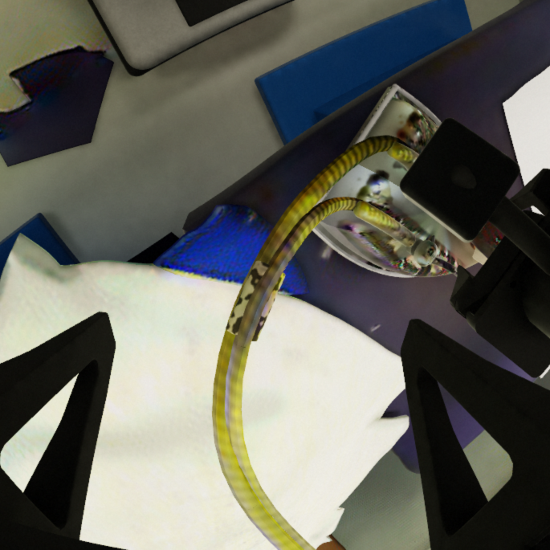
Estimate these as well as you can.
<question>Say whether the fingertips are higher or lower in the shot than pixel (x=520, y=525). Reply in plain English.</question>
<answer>In the shot, the fingertips appear higher than pixel (x=520, y=525).</answer>
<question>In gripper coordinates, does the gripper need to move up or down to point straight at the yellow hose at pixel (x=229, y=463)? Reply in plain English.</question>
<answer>In the end effector's frame, the vertical direction toward the yellow hose at pixel (x=229, y=463) is down.</answer>
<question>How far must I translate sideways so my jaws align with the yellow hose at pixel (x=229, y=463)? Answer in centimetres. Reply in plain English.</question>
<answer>With respect to the gripper tips, the lateral displacement of the yellow hose at pixel (x=229, y=463) is 1.6 cm to the left.</answer>
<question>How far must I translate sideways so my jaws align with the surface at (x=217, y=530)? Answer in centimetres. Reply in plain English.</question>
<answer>With respect to the gripper tips, the lateral displacement of the surface at (x=217, y=530) is 3.8 cm to the left.</answer>
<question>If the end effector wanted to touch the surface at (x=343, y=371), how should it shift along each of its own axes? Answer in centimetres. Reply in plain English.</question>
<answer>The hand-frame displacement from the fingertips to the surface at (x=343, y=371) is 7.4 cm to the right, 19.8 cm down and 16.3 cm forward.</answer>
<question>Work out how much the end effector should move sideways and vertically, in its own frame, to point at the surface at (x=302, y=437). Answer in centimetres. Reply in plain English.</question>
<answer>The alignment correction needed for the surface at (x=302, y=437) in the end effector's frame is 3.4 cm to the right and 22.0 cm down.</answer>
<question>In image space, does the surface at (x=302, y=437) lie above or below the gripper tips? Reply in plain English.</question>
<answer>The surface at (x=302, y=437) appears below the gripper tips in the photo.</answer>
